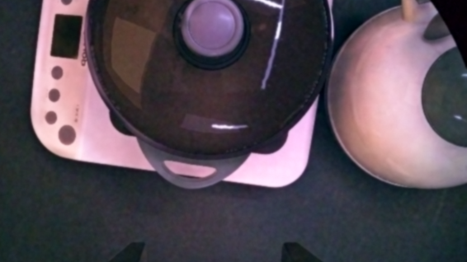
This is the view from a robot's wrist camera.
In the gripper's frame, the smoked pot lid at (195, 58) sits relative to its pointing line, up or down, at two inches up.
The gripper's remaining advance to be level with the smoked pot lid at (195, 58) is three inches.
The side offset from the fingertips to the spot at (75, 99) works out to three inches left.
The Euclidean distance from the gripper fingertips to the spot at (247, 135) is three inches.
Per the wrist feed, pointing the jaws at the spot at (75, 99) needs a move up.
